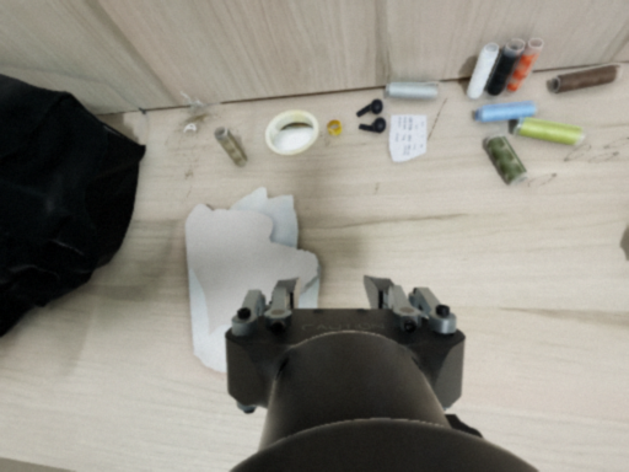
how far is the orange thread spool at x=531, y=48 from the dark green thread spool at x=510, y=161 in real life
11.6 cm
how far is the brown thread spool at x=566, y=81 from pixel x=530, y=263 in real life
21.1 cm
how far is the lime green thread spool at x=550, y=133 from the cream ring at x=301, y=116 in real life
28.6 cm
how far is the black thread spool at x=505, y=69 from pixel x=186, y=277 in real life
42.5 cm
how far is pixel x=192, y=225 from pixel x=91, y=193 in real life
11.0 cm
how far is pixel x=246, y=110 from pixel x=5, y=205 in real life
29.2 cm
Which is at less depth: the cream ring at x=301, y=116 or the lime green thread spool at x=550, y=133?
the lime green thread spool
